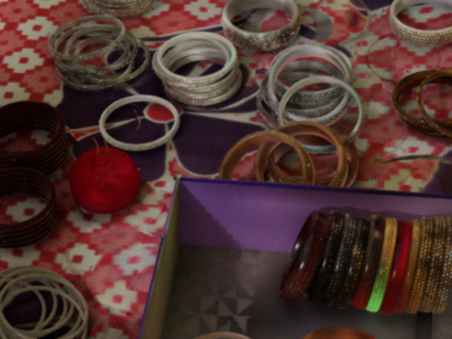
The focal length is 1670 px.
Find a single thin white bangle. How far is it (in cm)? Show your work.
Pixel: (162, 142)
Edges: (99, 123), (179, 123)
Size in the image = 179 - 99 = 80 px
True size ≈ 6.3 cm
Depth = focal length × true size / size in the image = 1670 × 6.3 / 80 = 131.5 cm
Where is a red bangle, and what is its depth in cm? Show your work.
Pixel: (400, 261)
Edges: (387, 314), (407, 220)
Size in the image = √((407 - 387)² + (314 - 220)²) = 96 px
True size ≈ 6.5 cm
Depth = focal length × true size / size in the image = 1670 × 6.5 / 96 = 113.1 cm
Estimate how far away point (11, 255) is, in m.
1.237
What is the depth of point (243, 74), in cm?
137.0
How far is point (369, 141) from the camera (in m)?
1.294
